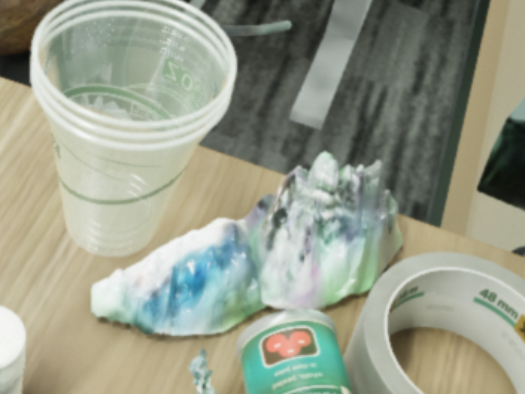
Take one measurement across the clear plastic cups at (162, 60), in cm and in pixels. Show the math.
True size ≈ 9.5 cm
Edge pixels: (31, 60), (237, 60)
Apparent size = 237 - 31 = 206 px
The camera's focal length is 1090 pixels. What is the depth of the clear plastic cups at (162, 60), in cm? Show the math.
Distance = focal length × true size / apparent size = 1090 × 9.5 / 206 = 50.3 cm
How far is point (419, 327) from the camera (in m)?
0.576
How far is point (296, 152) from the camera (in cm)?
216.2
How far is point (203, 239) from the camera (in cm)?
57.1
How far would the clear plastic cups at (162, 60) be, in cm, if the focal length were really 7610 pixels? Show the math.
Distance = focal length × true size / apparent size = 7610 × 9.5 / 206 = 350.9 cm
